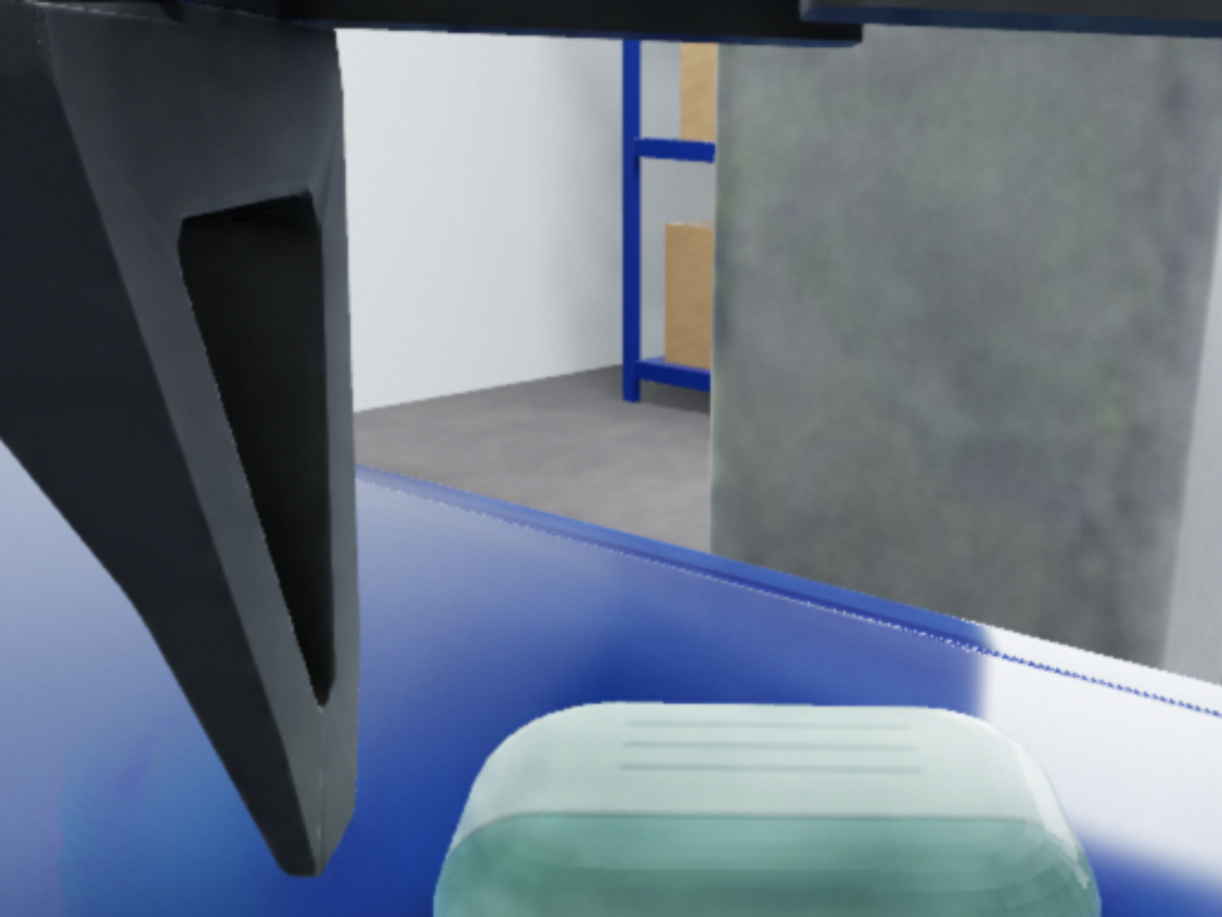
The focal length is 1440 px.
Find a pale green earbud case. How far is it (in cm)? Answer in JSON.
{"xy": [612, 889], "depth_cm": 11.9}
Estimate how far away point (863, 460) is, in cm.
44.7
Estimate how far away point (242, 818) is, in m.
0.165
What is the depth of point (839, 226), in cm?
43.1
